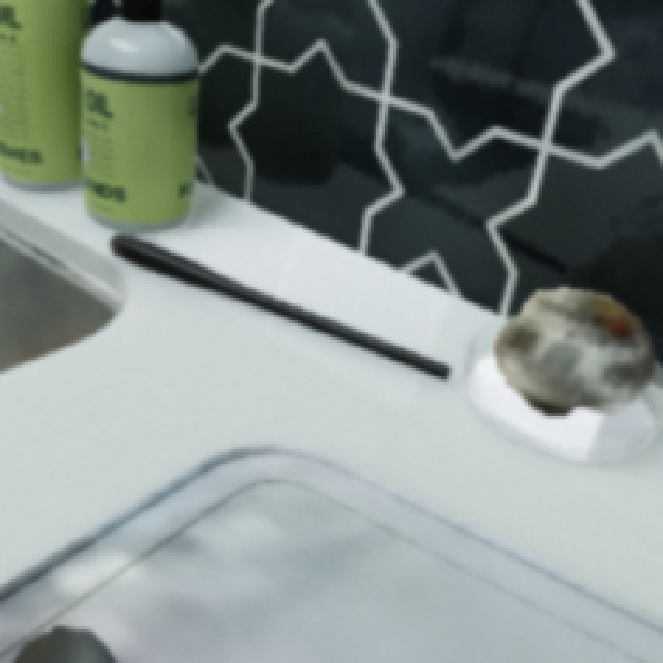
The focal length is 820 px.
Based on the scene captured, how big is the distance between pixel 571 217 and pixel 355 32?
0.17m

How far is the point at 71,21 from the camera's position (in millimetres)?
521

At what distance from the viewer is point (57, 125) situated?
0.55m

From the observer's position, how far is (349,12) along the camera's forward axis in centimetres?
49.1

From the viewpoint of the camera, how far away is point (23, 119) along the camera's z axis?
53.9 centimetres

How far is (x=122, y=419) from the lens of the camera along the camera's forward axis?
365mm

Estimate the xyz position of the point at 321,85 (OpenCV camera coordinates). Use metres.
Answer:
(-0.006, -0.158, 0.522)

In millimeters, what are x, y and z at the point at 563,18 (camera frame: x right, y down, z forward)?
(118, -159, 411)

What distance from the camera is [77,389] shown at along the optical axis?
381mm

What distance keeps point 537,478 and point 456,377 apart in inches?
3.17

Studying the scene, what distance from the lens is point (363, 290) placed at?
1.643 ft

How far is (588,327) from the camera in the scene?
0.38 m

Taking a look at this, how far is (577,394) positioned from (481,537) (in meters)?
0.09
